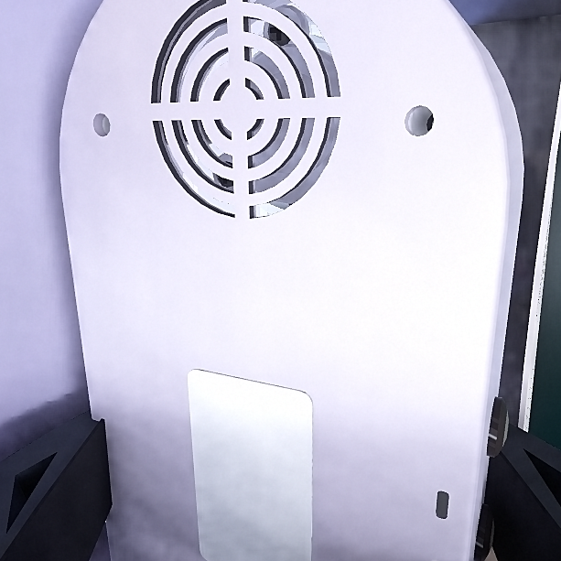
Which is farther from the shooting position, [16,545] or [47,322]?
[47,322]

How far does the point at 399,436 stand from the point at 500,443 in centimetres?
1.9

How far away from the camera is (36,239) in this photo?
97mm

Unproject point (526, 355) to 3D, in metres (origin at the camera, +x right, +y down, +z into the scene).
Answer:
(0.050, 0.015, 0.101)

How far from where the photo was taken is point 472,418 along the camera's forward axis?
0.063 metres

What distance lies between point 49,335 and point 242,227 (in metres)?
0.054

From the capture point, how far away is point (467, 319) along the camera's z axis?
61 millimetres

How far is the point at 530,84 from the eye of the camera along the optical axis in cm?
17.3

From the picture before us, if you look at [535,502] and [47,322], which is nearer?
[535,502]

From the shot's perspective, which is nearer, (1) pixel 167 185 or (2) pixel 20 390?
(1) pixel 167 185

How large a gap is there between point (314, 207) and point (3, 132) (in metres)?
0.059

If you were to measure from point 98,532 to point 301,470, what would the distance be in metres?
0.045

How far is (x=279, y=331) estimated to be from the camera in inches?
2.88

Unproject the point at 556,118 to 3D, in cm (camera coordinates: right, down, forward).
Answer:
(4.9, -2.9, 8.9)

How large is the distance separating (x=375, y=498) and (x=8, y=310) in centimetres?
7.3

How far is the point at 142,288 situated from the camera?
0.083m

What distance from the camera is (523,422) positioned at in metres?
0.105

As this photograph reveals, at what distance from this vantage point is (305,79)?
3.05 inches

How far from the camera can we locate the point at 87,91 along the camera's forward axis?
78 mm

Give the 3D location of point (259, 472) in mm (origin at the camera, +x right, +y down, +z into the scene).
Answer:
(-3, 31, 81)

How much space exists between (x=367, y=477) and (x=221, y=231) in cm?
4.1
